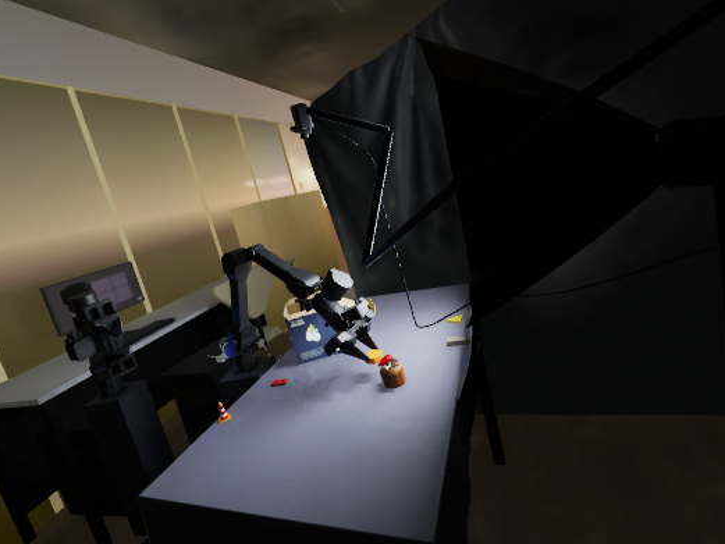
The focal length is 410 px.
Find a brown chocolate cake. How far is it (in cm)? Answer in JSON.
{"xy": [394, 374], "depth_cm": 93.4}
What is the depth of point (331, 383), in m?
1.049
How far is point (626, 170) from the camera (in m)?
0.835
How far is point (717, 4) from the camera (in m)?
0.328
